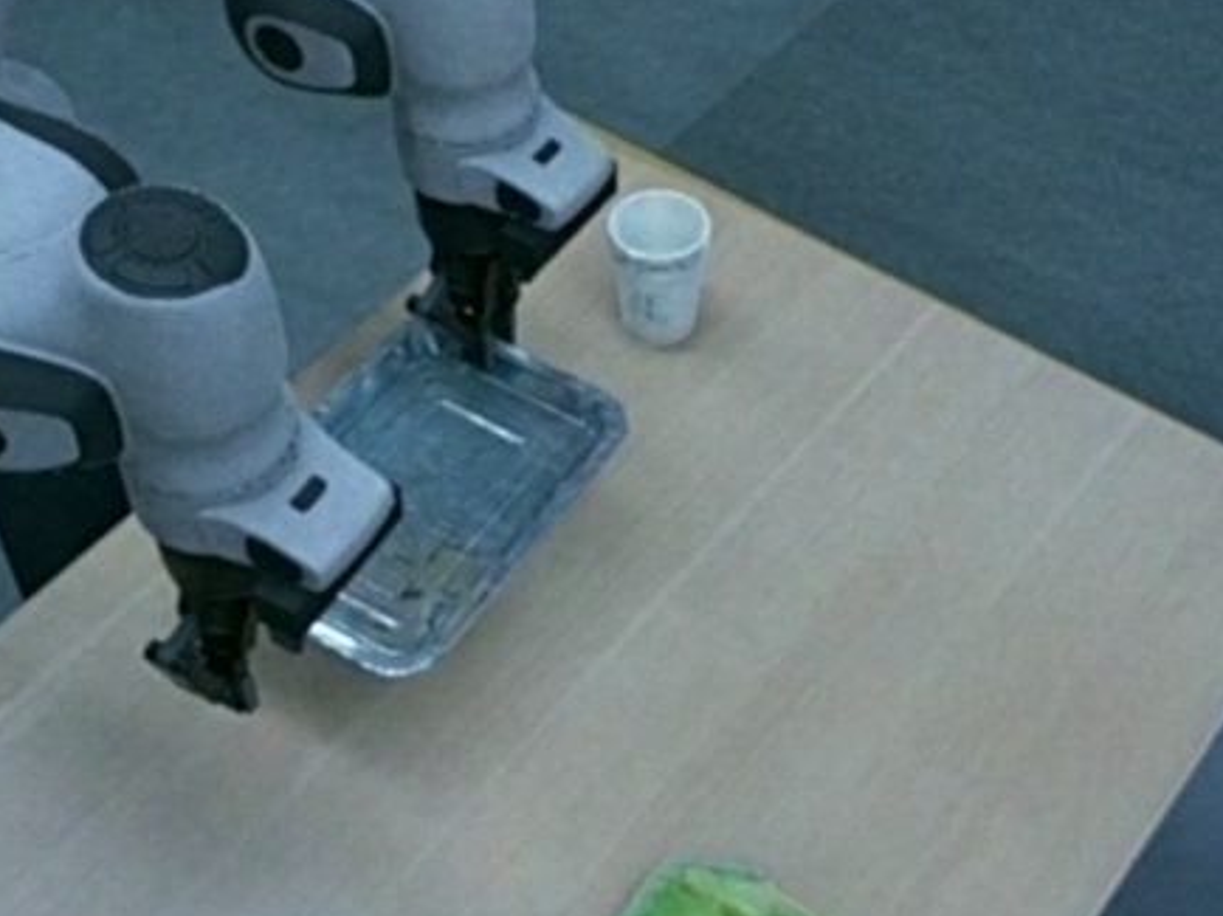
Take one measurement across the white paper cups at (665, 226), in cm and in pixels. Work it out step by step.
Actual size ≈ 7.5 cm
Edge pixels: (609, 226), (710, 226)
Size in pixels = 710 - 609 = 101 px
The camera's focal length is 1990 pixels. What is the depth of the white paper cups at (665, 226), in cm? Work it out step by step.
Distance = focal length * actual size / size in pixels = 1990 * 7.5 / 101 = 147.8 cm
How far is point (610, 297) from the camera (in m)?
1.548
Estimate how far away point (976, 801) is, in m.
1.254
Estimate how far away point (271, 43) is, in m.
1.129
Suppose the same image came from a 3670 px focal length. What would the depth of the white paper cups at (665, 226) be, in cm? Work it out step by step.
Distance = focal length * actual size / size in pixels = 3670 * 7.5 / 101 = 272.5 cm
